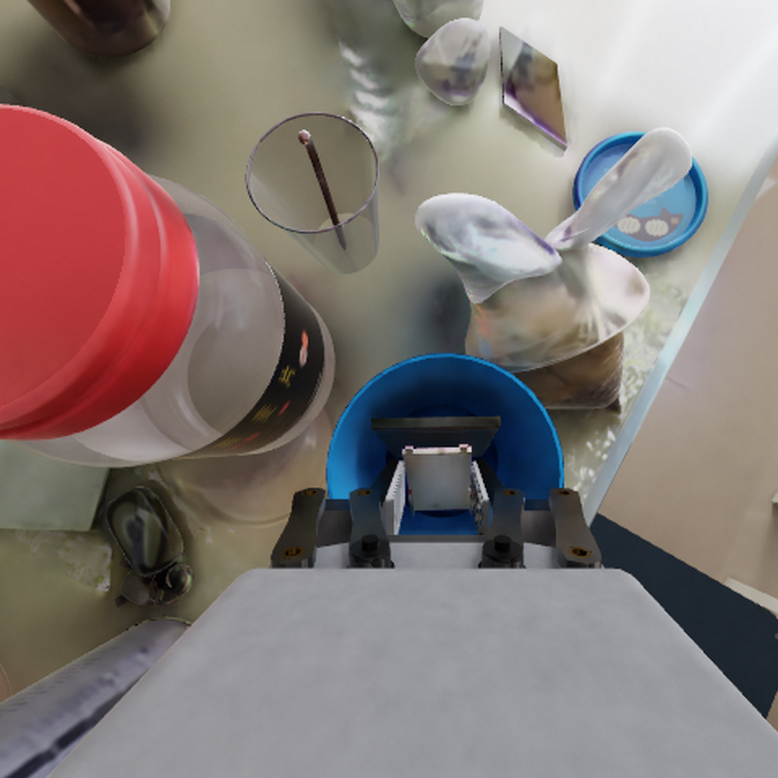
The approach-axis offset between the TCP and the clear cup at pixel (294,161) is 10 centimeters.
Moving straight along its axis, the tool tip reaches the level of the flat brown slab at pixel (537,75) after 19 centimeters.
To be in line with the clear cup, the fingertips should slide 11 centimeters to the left.
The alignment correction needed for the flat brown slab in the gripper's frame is 9 centimeters to the right and 32 centimeters up.
